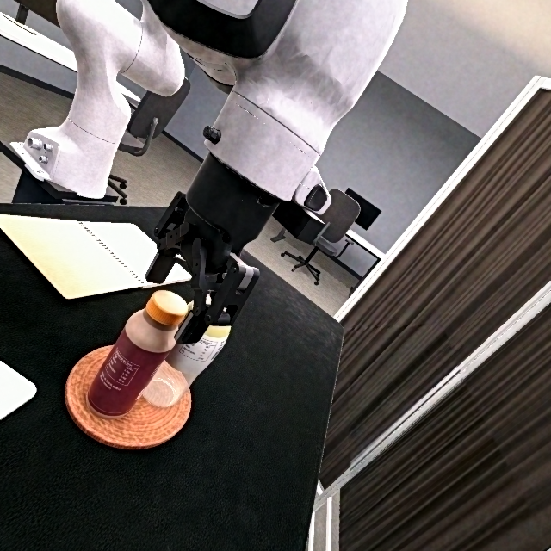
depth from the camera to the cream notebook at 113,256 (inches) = 24.4
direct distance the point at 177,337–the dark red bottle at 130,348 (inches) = 2.5
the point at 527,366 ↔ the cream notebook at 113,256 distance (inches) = 41.8
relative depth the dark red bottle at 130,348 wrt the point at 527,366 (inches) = -20.8
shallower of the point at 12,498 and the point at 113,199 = point at 12,498
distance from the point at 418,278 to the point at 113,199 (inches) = 41.7
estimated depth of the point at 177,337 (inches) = 11.4
